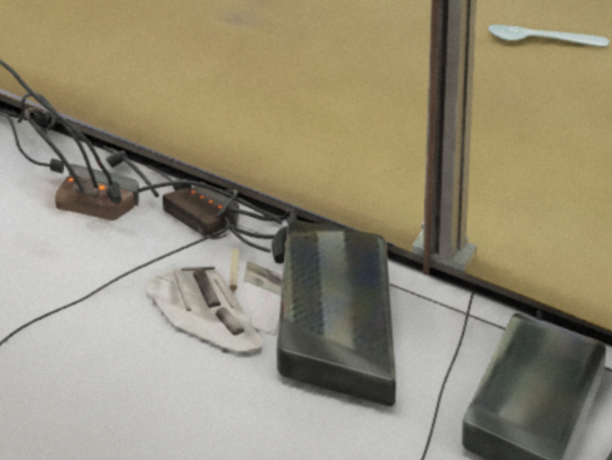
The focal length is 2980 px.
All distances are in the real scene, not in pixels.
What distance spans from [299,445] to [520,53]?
808 millimetres

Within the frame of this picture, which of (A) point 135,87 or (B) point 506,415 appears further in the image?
(A) point 135,87

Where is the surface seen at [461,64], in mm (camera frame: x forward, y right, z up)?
(3412, 178, 189)

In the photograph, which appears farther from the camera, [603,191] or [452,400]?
[603,191]

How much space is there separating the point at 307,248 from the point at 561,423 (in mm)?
421

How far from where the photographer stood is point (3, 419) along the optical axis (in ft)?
11.150

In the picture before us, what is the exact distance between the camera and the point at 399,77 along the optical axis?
390.3 cm

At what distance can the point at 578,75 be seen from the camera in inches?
153.71

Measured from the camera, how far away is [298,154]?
3.768 m

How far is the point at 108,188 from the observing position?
12.094ft

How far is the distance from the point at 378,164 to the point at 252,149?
163 mm

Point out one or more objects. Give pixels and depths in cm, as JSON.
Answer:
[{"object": "spoon", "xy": [512, 34], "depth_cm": 397.6}, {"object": "power supply", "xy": [338, 318], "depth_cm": 346.6}]

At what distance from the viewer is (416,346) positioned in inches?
137.71

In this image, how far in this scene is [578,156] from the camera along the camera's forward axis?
3.764m

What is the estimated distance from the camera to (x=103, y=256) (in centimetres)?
363.5

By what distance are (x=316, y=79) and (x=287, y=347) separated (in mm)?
580

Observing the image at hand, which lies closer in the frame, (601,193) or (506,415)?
(506,415)

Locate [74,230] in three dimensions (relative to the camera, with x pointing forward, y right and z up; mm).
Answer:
(3677, -286, 0)
